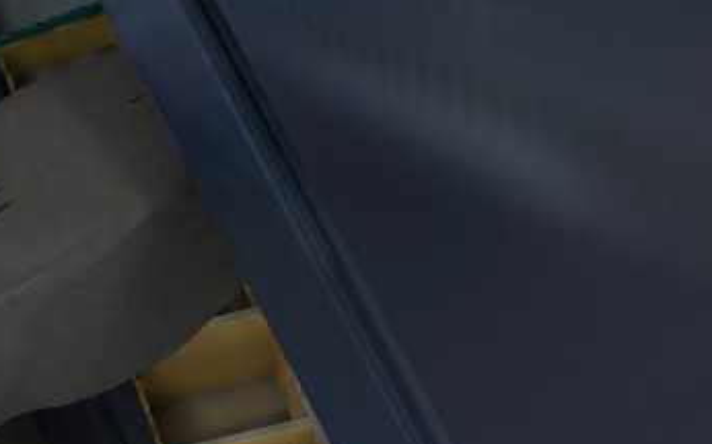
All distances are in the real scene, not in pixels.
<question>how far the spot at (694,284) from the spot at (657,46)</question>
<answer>approximately 10 cm</answer>
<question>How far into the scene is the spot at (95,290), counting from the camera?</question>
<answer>approximately 174 cm</answer>
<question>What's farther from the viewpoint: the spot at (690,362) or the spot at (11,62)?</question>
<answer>the spot at (11,62)</answer>
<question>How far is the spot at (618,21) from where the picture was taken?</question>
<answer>approximately 172 cm</answer>
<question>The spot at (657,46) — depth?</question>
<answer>approximately 172 cm</answer>
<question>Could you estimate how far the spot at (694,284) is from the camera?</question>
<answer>approximately 167 cm</answer>
